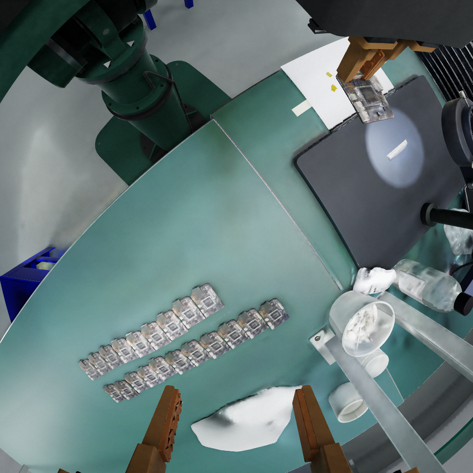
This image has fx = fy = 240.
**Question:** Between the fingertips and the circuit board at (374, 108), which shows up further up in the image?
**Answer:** the circuit board at (374, 108)

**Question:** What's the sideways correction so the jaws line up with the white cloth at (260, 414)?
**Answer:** 1.9 inches right

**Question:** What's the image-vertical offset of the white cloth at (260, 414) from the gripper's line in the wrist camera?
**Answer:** 14.5 inches down

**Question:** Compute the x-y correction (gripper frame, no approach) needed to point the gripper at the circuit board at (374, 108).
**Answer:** 4.3 inches right / 6.2 inches up

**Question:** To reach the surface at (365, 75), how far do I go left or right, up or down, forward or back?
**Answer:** 4.1 inches right / 7.4 inches up / 3.9 inches forward

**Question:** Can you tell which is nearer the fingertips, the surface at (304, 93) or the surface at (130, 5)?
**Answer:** the surface at (130, 5)

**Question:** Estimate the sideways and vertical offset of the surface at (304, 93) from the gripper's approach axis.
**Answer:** 4.4 inches right / 9.6 inches up

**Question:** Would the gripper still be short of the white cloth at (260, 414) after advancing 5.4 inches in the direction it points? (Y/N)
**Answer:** Y

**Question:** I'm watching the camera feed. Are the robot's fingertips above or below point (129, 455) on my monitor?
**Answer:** above

